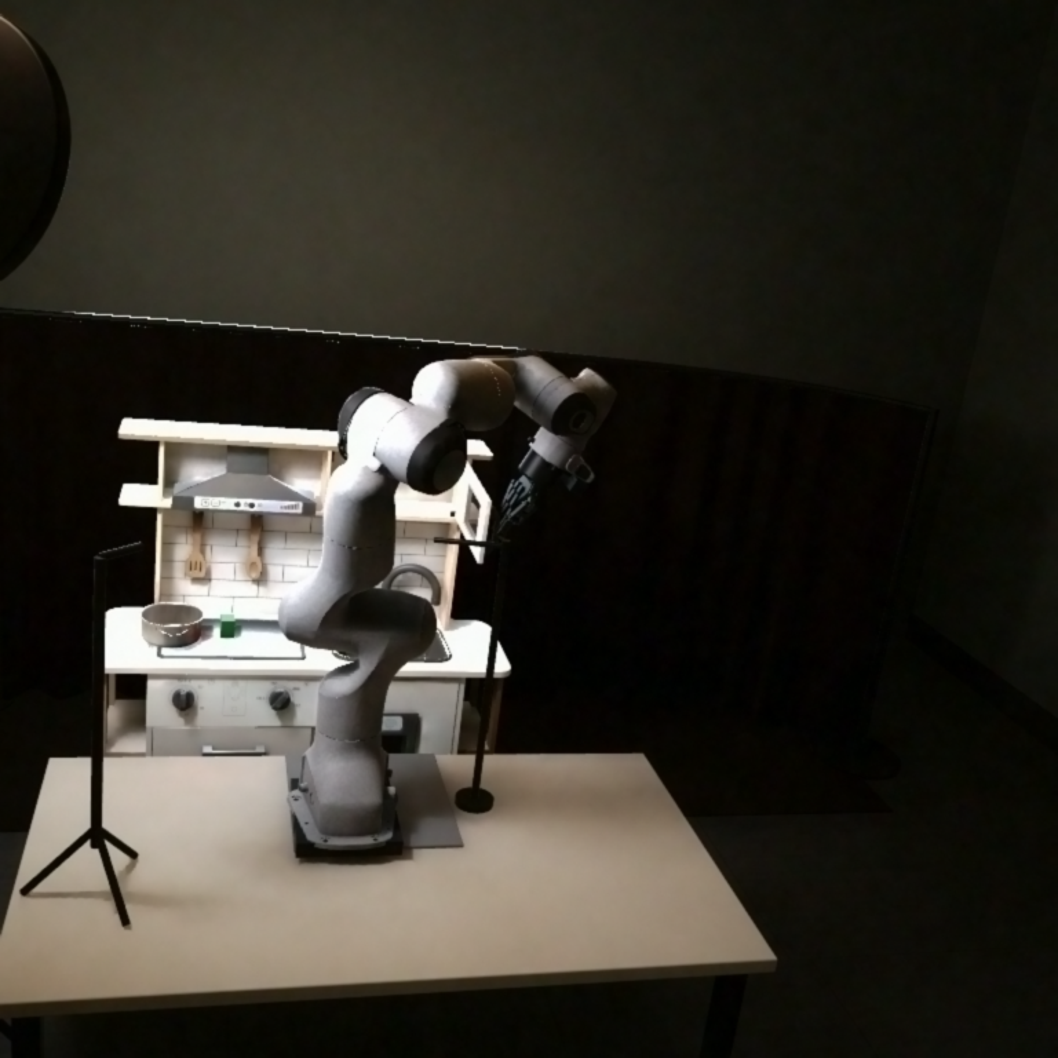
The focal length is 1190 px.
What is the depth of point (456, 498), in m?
2.436
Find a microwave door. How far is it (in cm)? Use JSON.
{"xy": [470, 518], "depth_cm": 229.5}
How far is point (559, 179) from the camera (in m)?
3.612
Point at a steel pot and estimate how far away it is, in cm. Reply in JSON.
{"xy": [168, 620], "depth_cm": 237.9}
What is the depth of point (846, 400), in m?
3.272
